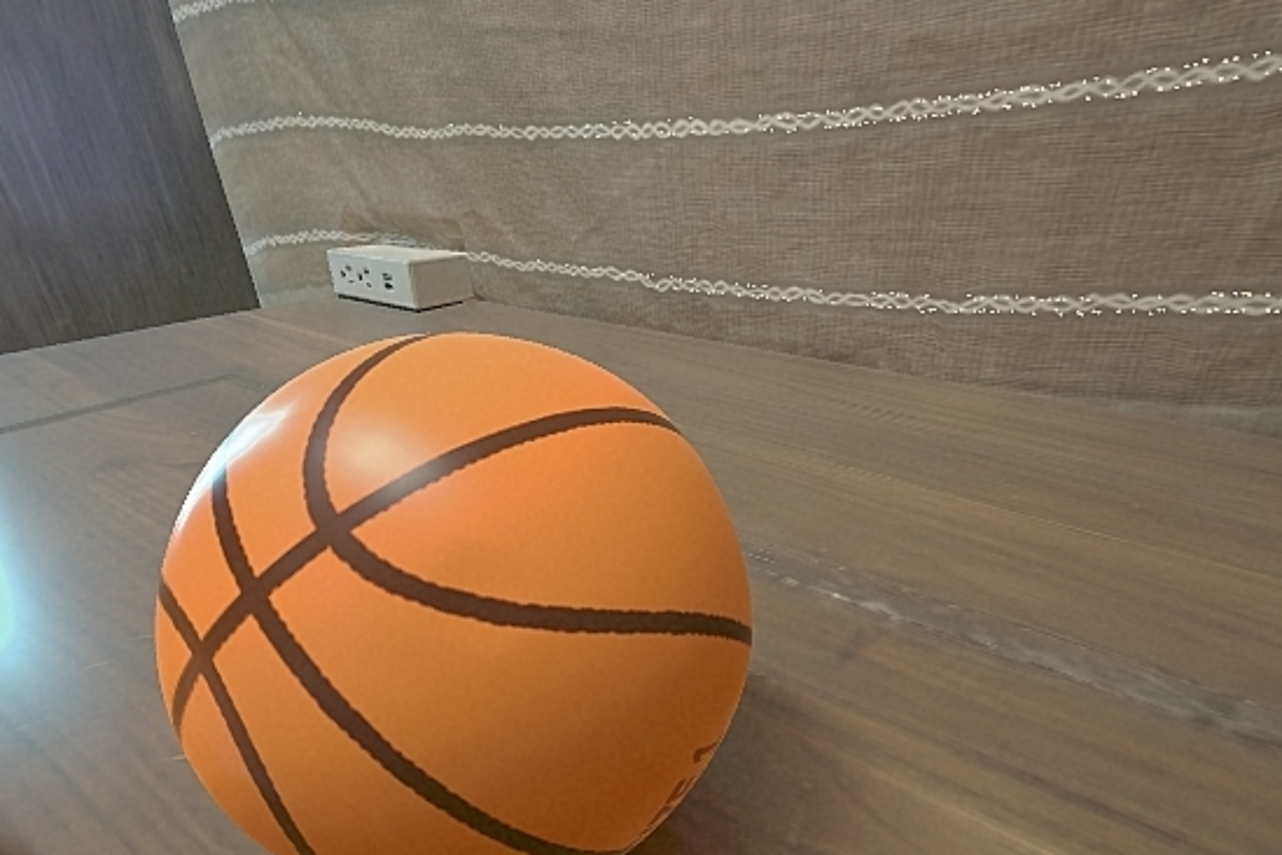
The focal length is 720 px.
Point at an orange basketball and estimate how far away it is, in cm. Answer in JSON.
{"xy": [505, 643], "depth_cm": 10.7}
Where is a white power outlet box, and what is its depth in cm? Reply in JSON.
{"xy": [421, 274], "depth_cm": 68.0}
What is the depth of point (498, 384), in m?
0.12
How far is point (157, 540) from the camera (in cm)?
30.8
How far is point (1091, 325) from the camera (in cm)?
42.6
